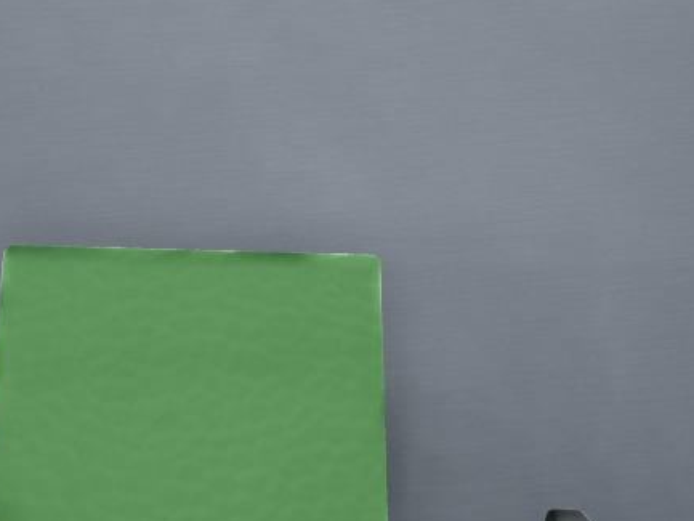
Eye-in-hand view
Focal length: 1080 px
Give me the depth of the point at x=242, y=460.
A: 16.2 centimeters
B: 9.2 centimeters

A: 16.2 centimeters

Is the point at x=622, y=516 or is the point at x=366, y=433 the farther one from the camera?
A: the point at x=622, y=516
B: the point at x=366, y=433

A: the point at x=622, y=516

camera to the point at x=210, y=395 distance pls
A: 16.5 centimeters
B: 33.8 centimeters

A: 16.5 centimeters

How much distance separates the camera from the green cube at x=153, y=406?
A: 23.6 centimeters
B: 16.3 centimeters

B: 16.3 centimeters

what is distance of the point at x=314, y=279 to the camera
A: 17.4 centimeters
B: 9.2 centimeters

A: 17.4 centimeters

